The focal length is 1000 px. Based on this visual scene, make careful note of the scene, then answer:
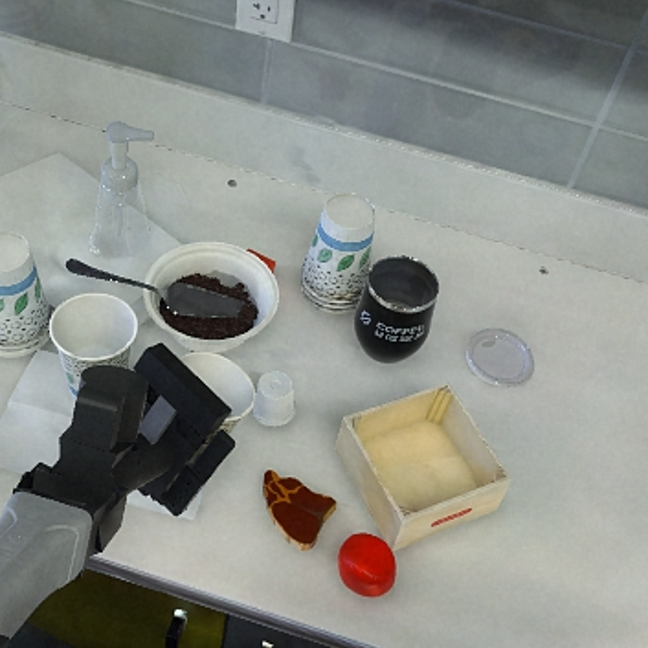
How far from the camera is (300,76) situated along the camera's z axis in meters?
1.248

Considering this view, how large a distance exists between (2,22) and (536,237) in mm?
756

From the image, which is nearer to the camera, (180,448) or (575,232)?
(180,448)

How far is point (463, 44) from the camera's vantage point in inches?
45.61

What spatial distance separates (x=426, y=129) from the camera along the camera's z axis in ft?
4.127

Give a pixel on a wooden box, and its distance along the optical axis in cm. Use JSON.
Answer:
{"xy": [443, 463], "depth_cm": 110.2}

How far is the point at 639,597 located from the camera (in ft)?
3.400

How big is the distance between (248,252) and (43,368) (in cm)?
27.4

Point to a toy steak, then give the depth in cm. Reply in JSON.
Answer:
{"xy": [289, 518], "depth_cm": 102.3}

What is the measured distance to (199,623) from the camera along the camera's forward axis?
106.7 centimetres

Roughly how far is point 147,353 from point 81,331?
22.7cm

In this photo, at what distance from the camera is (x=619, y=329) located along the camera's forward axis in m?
1.272

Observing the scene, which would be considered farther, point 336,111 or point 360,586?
point 336,111

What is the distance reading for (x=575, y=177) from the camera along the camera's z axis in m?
1.254

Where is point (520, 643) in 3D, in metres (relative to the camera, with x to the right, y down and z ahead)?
(0.193, 0.315, 0.986)

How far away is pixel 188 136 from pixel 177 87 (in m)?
0.079

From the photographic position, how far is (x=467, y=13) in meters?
1.129

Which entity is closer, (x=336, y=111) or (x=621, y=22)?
(x=621, y=22)

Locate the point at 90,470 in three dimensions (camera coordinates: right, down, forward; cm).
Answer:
(-19.2, 12.1, 81.5)
